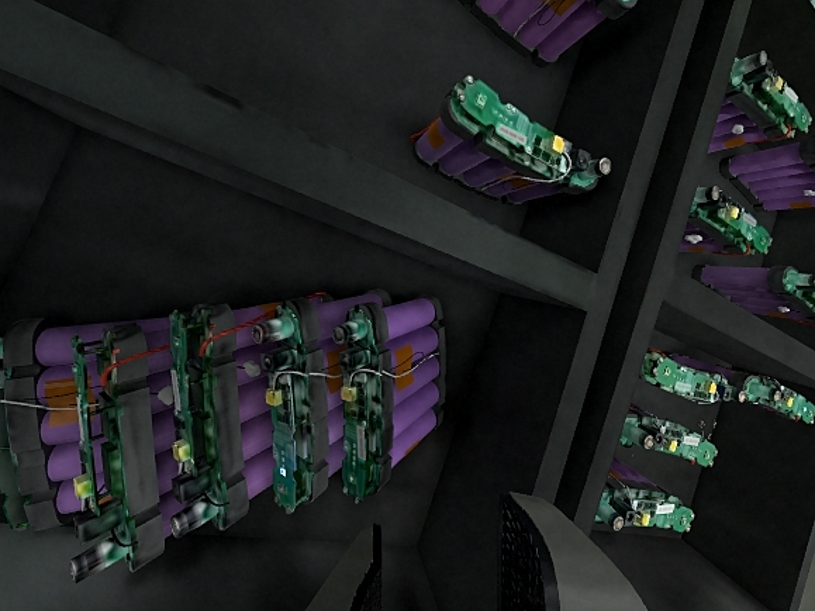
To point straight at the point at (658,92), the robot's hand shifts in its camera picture up.
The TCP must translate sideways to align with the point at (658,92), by 0.152 m right.
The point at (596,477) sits 0.165 m from the gripper's fingertips.
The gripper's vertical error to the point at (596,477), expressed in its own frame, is 0.062 m down.
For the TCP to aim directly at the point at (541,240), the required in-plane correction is 0.093 m right and 0.100 m up.
